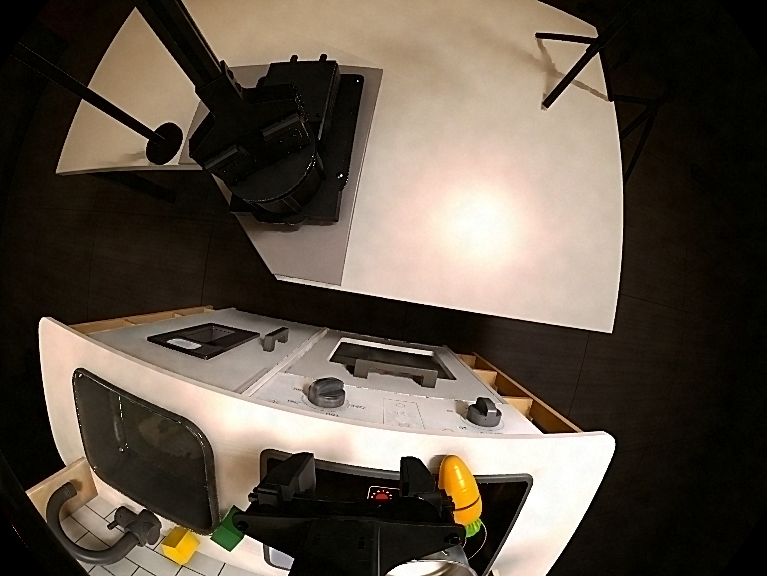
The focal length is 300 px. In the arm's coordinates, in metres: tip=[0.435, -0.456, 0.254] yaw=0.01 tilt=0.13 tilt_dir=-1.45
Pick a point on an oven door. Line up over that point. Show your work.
Oven door: at (361, 370)
Going straight down, the gripper lands at: (369, 363)
Offset right in the picture ≈ -0.012 m
Offset up in the picture ≈ -0.011 m
Picture right, in the arm's axes = (cos(yaw), sin(yaw)) = (cos(0.01), sin(0.01)) = (1.000, 0.010)
Picture up, in the arm's axes = (-sin(yaw), cos(yaw)) = (-0.010, 1.000)
Move = offset right × picture right + offset up × picture up = -0.012 × (1.000, 0.010) + (-0.011) × (-0.010, 1.000) = (-0.012, -0.011) m
Goal = tip + move = (0.435, -0.456) + (-0.012, -0.011) = (0.423, -0.467) m
Distance to move = √((-0.012)² + (-0.011)²) = 0.016 m
Already lined up (within 0.02 m)? 0.016 < 0.02, so yes
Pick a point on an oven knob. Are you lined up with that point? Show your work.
Oven knob: at (322, 390)
Going straight down, the gripper lands at: (369, 363)
Offset right in the picture ≈ -0.045 m
Offset up in the picture ≈ 0.001 m
Picture right, in the arm's axes = (cos(yaw), sin(yaw)) = (cos(0.01), sin(0.01)) = (1.000, 0.010)
Picture up, in the arm's axes = (-sin(yaw), cos(yaw)) = (-0.010, 1.000)
Move = offset right × picture right + offset up × picture up = -0.045 × (1.000, 0.010) + 0.001 × (-0.010, 1.000) = (-0.045, 0.001) m
Goal = tip + move = (0.435, -0.456) + (-0.045, 0.001) = (0.390, -0.455) m
Distance to move = √((-0.045)² + 0.001²) = 0.045 m
Lined up (within 0.02 m)? 0.045 ≥ 0.02, so no
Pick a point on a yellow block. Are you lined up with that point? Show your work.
Yellow block: at (183, 545)
Going straight down, the gripper lands at: (369, 363)
Offset right in the picture ≈ -0.230 m
Offset up in the picture ≈ -0.209 m
Picture right, in the arm's axes = (cos(yaw), sin(yaw)) = (cos(0.01), sin(0.01)) = (1.000, 0.010)
Picture up, in the arm's axes = (-sin(yaw), cos(yaw)) = (-0.010, 1.000)
Move = offset right × picture right + offset up × picture up = -0.230 × (1.000, 0.010) + (-0.209) × (-0.010, 1.000) = (-0.228, -0.211) m
Goal = tip + move = (0.435, -0.456) + (-0.228, -0.211) = (0.207, -0.667) m
Distance to move = √((-0.228)² + (-0.211)²) = 0.311 m
Lined up (within 0.02 m)? 0.311 ≥ 0.02, so no
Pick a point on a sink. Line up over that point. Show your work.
Sink: at (144, 459)
Going straight down, the gripper lands at: (369, 363)
Offset right in the picture ≈ -0.337 m
Offset up in the picture ≈ -0.148 m
Picture right, in the arm's axes = (cos(yaw), sin(yaw)) = (cos(0.01), sin(0.01)) = (1.000, 0.010)
Picture up, in the arm's axes = (-sin(yaw), cos(yaw)) = (-0.010, 1.000)
Move = offset right × picture right + offset up × picture up = -0.337 × (1.000, 0.010) + (-0.148) × (-0.010, 1.000) = (-0.336, -0.151) m
Goal = tip + move = (0.435, -0.456) + (-0.336, -0.151) = (0.099, -0.607) m
Distance to move = √((-0.336)² + (-0.151)²) = 0.368 m
Already lined up (within 0.02 m)? 0.368 ≥ 0.02, so no
